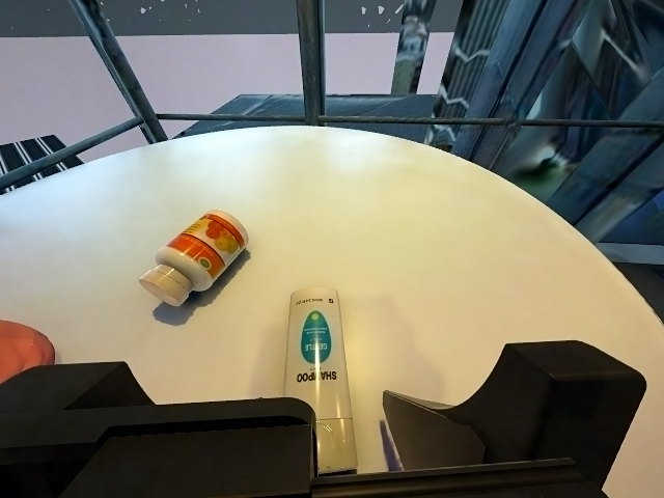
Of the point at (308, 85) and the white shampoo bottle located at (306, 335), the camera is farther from the point at (308, 85).
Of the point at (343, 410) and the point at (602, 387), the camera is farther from the point at (343, 410).
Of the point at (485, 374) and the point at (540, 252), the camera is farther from the point at (540, 252).
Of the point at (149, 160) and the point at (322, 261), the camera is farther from the point at (149, 160).
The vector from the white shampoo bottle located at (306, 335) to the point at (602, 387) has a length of 149 millimetres.
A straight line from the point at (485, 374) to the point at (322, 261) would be 179 millimetres long.
